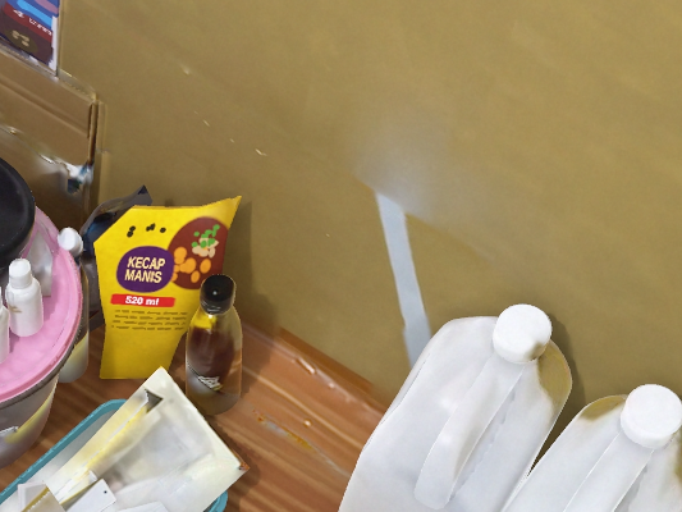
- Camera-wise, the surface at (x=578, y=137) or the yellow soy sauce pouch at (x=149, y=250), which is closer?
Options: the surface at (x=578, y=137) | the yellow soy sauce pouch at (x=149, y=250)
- the surface at (x=578, y=137)
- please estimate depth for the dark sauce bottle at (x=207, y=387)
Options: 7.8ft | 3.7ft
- 7.8ft
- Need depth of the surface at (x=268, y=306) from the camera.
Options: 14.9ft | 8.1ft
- 8.1ft
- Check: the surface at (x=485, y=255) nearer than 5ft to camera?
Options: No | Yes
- No
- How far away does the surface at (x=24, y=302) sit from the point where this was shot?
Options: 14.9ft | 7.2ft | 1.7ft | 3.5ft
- 7.2ft
